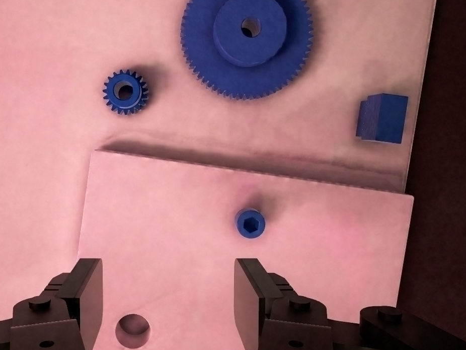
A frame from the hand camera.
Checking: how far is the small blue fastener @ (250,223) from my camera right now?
About 0.205 m
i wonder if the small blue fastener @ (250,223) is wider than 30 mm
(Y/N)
N
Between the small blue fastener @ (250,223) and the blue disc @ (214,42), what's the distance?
About 0.083 m
